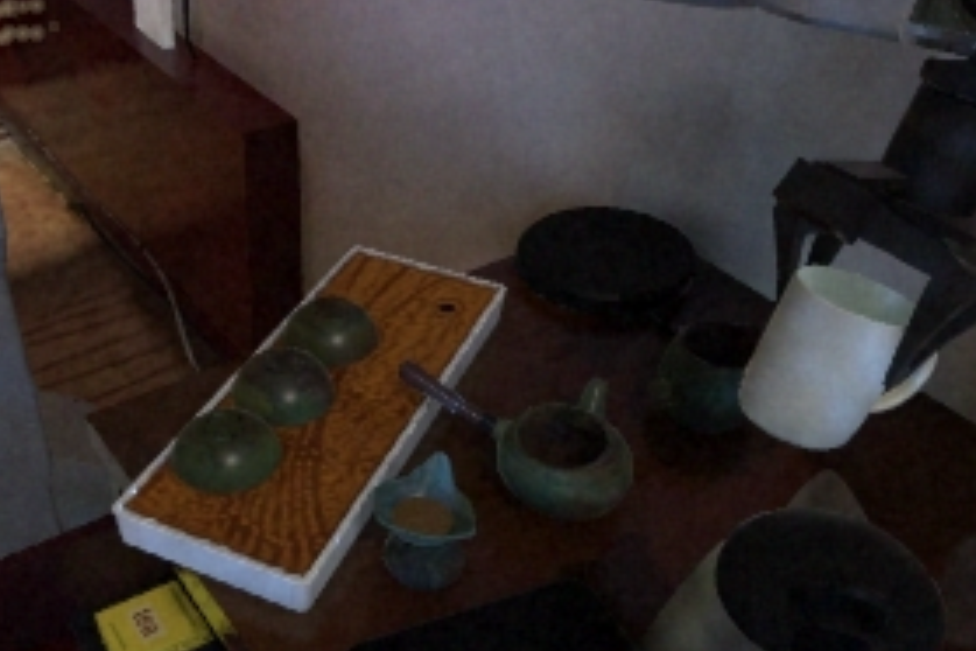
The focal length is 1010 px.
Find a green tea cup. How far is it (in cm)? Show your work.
Position in the image: (344, 337)
Opposite edges: (295, 311), (374, 350)
Size in pixels = sqrt((374 - 295)^2 + (350 - 311)^2) = 88 px
True size ≈ 7.2 cm
Depth = focal length * true size / size in pixels = 1010 * 7.2 / 88 = 82.6 cm
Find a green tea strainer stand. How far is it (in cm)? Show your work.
Position in the image: (414, 519)
Opposite edges: (398, 476), (450, 580)
Size in pixels = sqrt((450 - 398)^2 + (580 - 476)^2) = 116 px
True size ≈ 7.8 cm
Depth = focal length * true size / size in pixels = 1010 * 7.8 / 116 = 67.9 cm
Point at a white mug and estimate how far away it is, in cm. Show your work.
Position in the image: (830, 348)
Opposite edges: (801, 446), (881, 285)
Size in pixels = sqrt((881 - 801)^2 + (446 - 285)^2) = 180 px
True size ≈ 11.1 cm
Depth = focal length * true size / size in pixels = 1010 * 11.1 / 180 = 62.3 cm
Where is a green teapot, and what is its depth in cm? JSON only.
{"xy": [585, 474], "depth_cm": 68.8}
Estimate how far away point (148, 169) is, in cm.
195.4
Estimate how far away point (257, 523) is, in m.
0.68
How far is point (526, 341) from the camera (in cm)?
89.1
